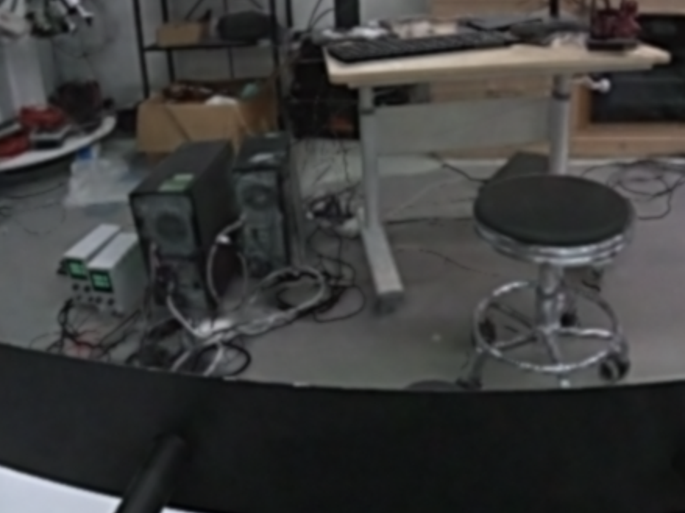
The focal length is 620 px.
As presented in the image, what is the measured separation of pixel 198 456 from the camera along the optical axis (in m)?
0.08

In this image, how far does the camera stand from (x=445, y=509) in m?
0.07

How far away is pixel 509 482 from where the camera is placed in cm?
7.2

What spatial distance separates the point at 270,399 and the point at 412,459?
0.060 feet

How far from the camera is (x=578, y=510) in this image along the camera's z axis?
0.07 metres

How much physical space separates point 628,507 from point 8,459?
0.09 metres

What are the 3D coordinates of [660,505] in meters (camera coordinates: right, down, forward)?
(0.041, 0.036, 0.072)

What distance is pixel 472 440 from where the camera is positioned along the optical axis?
2.75 inches

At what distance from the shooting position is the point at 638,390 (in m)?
0.07

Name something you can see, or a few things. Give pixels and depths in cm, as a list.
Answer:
- black stand [503, 446]: 7.0 cm

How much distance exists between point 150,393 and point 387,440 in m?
0.03

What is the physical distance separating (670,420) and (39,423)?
0.08 metres

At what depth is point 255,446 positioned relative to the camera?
7.5 cm

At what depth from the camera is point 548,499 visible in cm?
7.3

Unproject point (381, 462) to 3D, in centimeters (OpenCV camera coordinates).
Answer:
(0.4, 2.5, 7.3)
